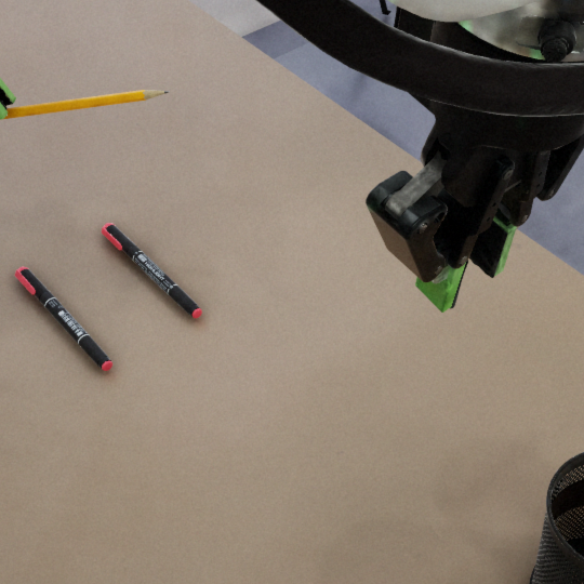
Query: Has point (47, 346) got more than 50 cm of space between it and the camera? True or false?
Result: True.
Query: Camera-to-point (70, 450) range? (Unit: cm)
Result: About 76.5 cm.
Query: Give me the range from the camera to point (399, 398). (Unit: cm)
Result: About 78.0 cm.
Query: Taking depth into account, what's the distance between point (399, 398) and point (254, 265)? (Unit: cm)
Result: About 17.9 cm.
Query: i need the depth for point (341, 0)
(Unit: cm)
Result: About 34.2 cm.
